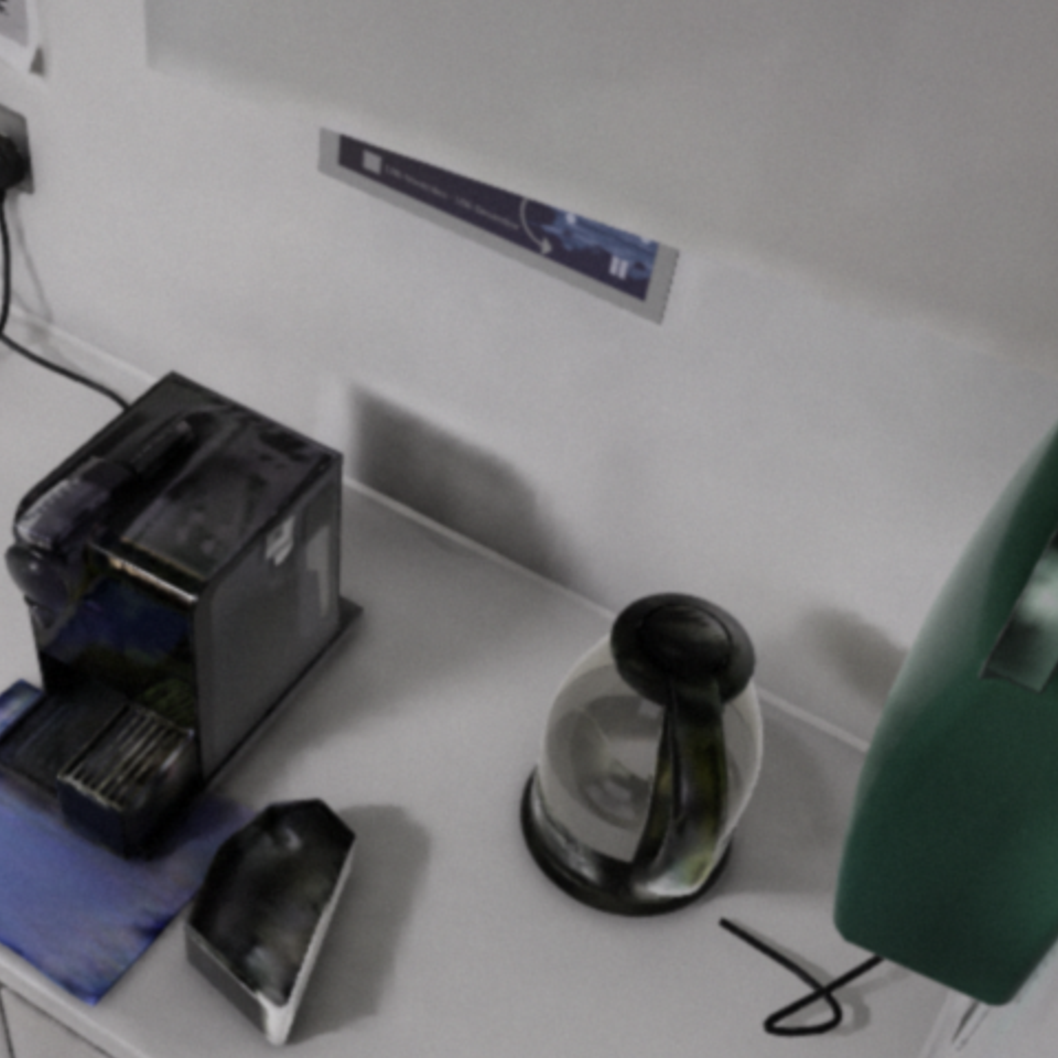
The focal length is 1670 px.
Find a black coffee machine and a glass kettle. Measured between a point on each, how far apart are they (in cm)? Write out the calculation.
Black coffee machine: at (214, 587), depth ≈ 119.9 cm
Glass kettle: at (635, 757), depth ≈ 120.5 cm
Difference across the image ≈ 32.6 cm
Depth difference = 120.5 - 119.9 = 0.6 cm
Total distance = √(difference across the image² + depth difference²) = √(32.6² + 0.6²) = 32.6 cm
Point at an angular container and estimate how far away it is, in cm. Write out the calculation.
Position in the image: (258, 922)
Edge pixels: (227, 1000), (302, 800)
Size in pixels = √((302 - 227)² + (1000 - 800)²) = 214 px
Physical size ≈ 16.6 cm
Distance = focal length · physical size / size in pixels = 1670 · 16.6 / 214 = 129.5 cm
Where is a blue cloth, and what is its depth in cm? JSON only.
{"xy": [1, 871], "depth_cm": 130.0}
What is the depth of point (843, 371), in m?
1.218
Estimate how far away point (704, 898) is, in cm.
134.1
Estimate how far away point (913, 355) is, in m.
1.177
